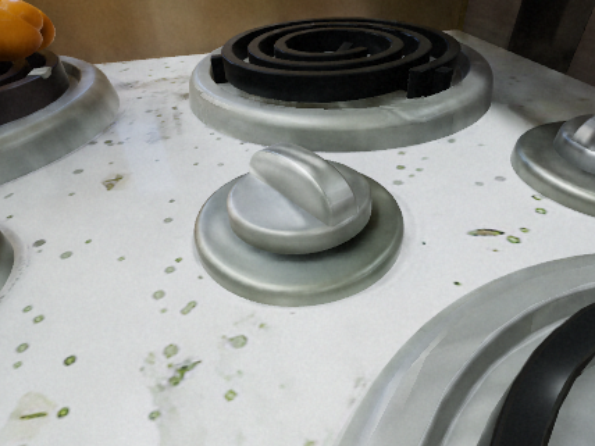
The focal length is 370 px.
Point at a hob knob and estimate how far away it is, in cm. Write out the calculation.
Position in the image: (299, 192)
Endpoints: (279, 252), (319, 156)
Span in pixels = sqrt((319 - 279)^2 + (252 - 156)^2) = 104 px
Actual span: about 2.2 cm
Depth = focal length * actual span / span in pixels = 370 * 2.2 / 104 = 7.8 cm
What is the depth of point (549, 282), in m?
0.063
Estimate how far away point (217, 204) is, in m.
0.095
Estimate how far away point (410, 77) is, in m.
0.131
